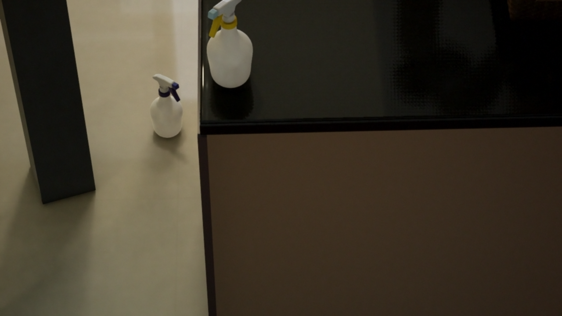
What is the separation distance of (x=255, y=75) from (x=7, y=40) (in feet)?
2.607

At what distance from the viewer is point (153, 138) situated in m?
3.788

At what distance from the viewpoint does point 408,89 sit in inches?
107.31

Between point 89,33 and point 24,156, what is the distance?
19.03 inches

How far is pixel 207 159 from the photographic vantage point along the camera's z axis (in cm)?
274.4

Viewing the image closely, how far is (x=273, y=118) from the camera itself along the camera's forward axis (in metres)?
2.677

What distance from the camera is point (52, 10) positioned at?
3169 millimetres

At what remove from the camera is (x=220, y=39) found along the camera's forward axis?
265.5cm

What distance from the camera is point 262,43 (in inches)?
110.51

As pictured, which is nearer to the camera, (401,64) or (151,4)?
(401,64)

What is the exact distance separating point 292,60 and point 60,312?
102.1 centimetres

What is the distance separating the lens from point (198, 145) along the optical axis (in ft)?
8.897

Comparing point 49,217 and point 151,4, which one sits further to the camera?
point 151,4

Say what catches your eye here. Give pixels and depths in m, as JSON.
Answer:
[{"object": "white spray bottle", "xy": [225, 50], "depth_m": 2.651}]

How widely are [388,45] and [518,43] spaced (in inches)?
10.10

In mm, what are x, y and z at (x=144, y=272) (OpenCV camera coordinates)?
(-337, 283, 3499)

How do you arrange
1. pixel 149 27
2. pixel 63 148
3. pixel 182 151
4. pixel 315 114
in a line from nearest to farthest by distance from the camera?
pixel 315 114 → pixel 63 148 → pixel 182 151 → pixel 149 27

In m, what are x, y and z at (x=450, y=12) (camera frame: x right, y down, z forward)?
(0.342, -0.295, 2.865)
